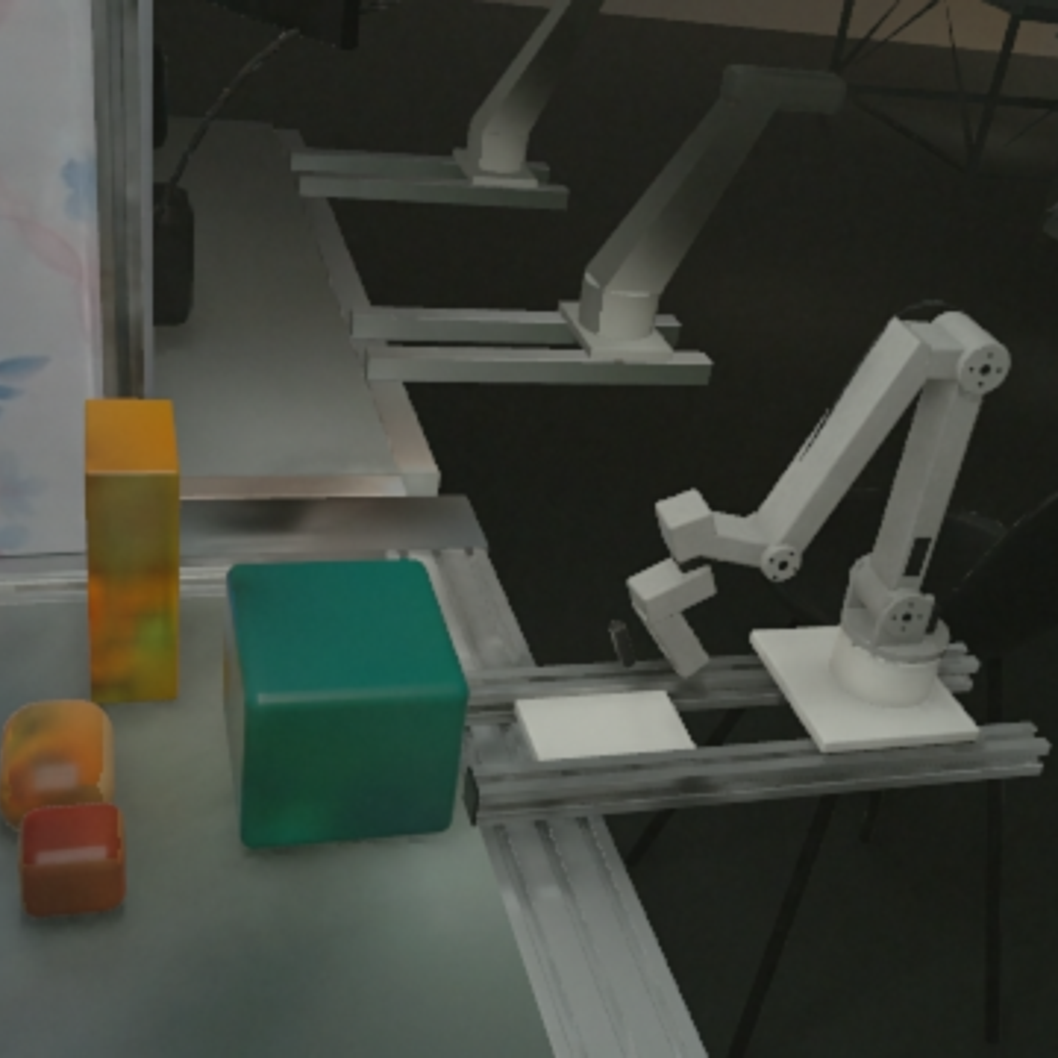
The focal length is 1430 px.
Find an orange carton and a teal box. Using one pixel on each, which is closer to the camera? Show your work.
Orange carton: at (133, 427), depth ≈ 98.5 cm
Teal box: at (339, 765), depth ≈ 89.5 cm
Depths: 89.5 < 98.5
Answer: teal box
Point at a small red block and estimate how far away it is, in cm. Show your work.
Location: (57, 850)
Edge pixels: (72, 805), (72, 913)
Size in pixels = 913 - 805 = 108 px
Actual size ≈ 6.3 cm
Distance = focal length × actual size / size in pixels = 1430 × 6.3 / 108 = 83.4 cm
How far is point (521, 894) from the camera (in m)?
0.94
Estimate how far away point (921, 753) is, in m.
1.06
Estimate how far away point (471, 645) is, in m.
1.17
